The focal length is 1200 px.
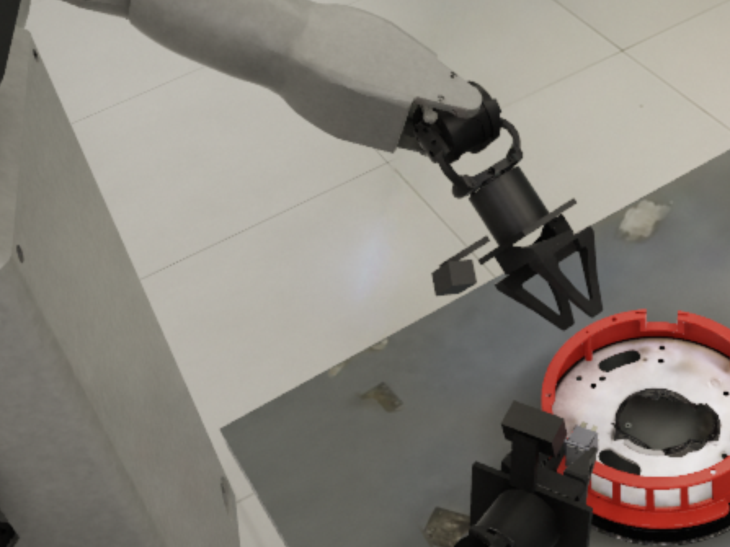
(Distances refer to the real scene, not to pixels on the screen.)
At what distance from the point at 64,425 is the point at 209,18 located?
24.24 inches

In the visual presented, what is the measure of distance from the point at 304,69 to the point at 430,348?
373 millimetres

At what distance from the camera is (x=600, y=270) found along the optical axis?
53.13 inches

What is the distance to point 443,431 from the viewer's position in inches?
48.47

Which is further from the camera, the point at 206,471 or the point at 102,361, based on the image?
the point at 206,471

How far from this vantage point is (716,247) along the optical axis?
1342 millimetres

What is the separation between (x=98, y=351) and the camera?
0.59m

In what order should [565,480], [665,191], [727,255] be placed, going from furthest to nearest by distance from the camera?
[665,191], [727,255], [565,480]

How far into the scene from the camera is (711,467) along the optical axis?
3.461 feet

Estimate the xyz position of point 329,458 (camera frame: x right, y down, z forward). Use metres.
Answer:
(-0.036, 0.188, 1.235)

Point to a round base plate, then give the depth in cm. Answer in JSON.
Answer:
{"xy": [698, 353], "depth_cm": 120.0}

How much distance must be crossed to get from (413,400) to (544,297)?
19.5cm

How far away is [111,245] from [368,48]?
47.6 centimetres

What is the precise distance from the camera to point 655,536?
1.09 m

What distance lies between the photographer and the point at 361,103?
1090 millimetres

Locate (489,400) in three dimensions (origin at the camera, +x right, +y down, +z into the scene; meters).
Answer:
(0.129, 0.132, 1.248)

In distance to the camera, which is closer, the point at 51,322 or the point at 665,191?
the point at 51,322

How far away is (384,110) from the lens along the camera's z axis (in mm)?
1091
